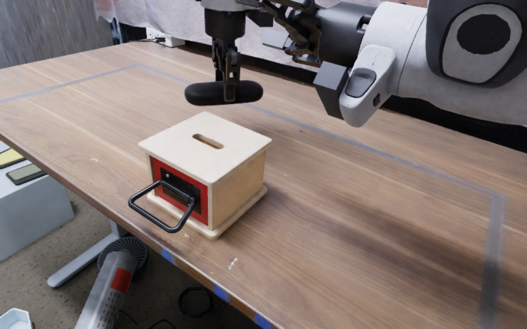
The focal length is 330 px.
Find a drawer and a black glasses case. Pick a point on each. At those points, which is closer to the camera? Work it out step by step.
Drawer: at (180, 188), depth: about 49.5 cm
Black glasses case: at (215, 93), depth: about 65.1 cm
Depths: 49.5 < 65.1
Closer to the camera: drawer
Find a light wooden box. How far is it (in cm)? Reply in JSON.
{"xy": [173, 147], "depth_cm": 49.1}
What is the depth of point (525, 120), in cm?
29.2
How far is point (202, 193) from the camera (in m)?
0.471
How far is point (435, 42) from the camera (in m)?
0.259
